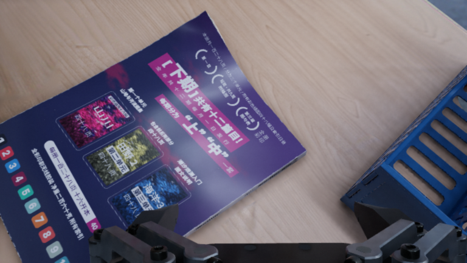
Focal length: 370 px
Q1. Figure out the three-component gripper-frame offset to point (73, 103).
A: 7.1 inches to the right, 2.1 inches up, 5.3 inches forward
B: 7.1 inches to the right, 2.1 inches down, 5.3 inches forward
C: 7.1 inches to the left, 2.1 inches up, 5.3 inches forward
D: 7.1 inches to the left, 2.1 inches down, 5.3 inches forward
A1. C

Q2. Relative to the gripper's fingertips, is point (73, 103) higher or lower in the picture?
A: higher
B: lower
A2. A

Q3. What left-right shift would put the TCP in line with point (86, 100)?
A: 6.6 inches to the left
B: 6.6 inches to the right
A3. A

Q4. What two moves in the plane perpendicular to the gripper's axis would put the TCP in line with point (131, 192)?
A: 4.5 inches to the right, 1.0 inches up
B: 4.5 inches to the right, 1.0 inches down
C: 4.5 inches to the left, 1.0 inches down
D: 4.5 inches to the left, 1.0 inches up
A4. C

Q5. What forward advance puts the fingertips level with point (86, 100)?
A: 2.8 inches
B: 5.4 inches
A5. B

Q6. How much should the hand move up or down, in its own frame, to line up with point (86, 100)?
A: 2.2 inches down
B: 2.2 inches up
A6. B

